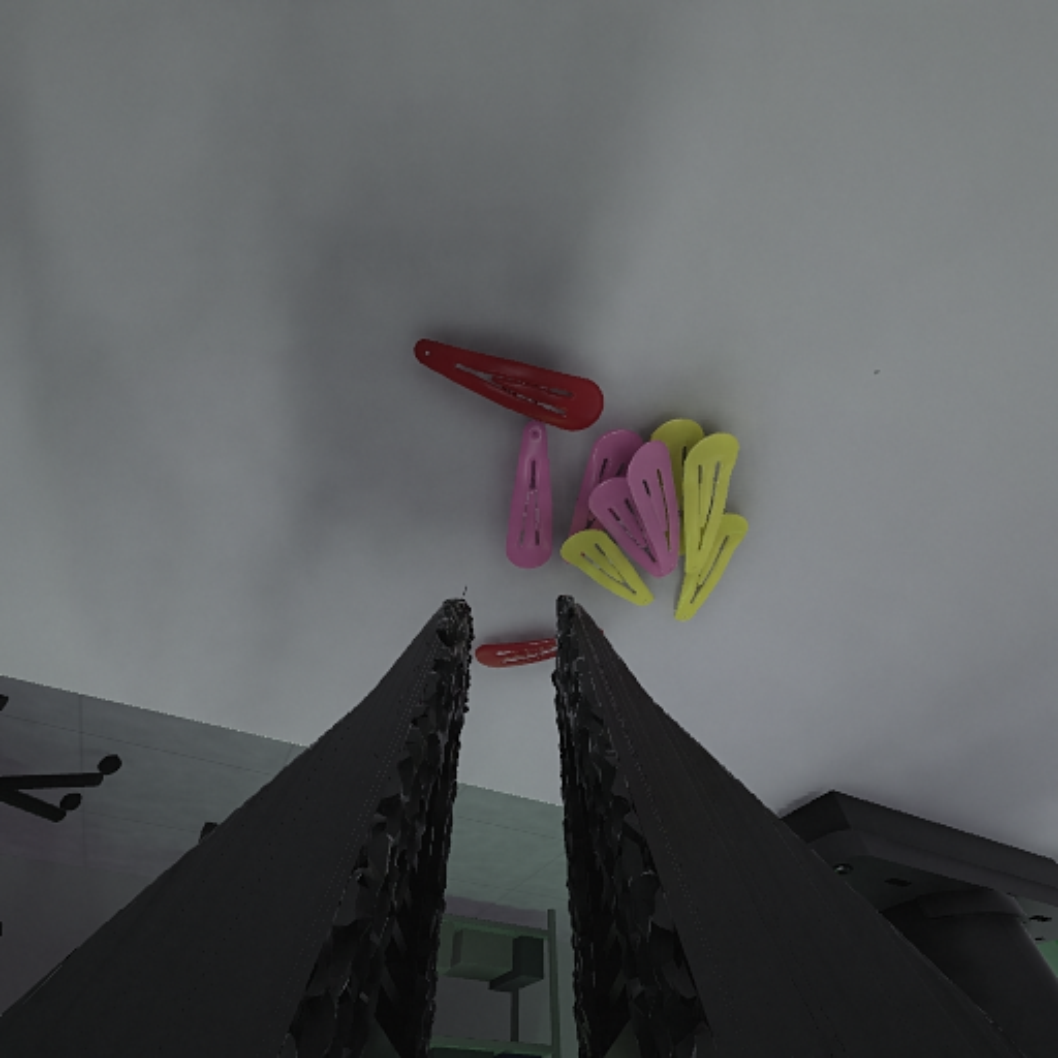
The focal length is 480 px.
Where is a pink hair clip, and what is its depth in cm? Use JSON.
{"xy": [527, 556], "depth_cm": 13.8}
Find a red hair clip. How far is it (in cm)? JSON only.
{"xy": [592, 403], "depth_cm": 11.2}
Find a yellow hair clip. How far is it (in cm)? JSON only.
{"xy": [734, 530], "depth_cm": 13.2}
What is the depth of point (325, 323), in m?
0.104
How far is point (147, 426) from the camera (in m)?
0.118
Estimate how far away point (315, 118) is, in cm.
8.5
